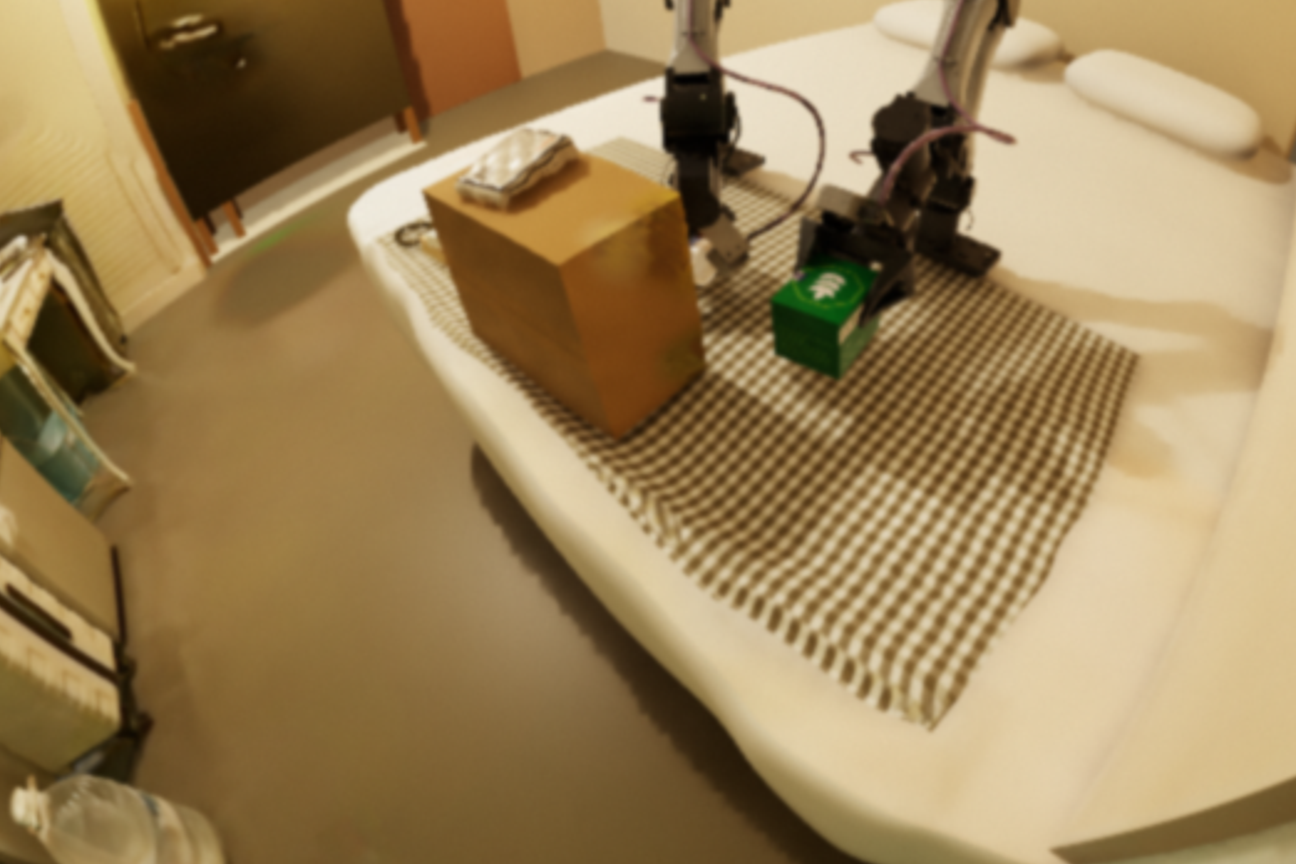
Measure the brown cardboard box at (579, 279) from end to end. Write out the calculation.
Physical span ≈ 28.7 cm
Edges: (545, 176), (629, 429)
Span in the image = √((629 − 545)² + (429 − 176)²) = 267 px
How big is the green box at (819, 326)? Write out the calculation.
Physical span ≈ 11.5 cm
Edges: (806, 367), (841, 261)
Span in the image = √((841 − 806)² + (367 − 261)²) = 112 px
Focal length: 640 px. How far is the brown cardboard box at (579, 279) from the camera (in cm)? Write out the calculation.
Depth = focal length × physical span / span in the image = 640 × 28.7 / 267 = 68.8 cm
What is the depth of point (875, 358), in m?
0.78
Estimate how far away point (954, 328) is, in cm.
81.4
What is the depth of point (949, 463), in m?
0.65
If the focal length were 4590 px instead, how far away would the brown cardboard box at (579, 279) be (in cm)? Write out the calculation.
Depth = focal length × physical span / span in the image = 4590 × 28.7 / 267 = 493.4 cm
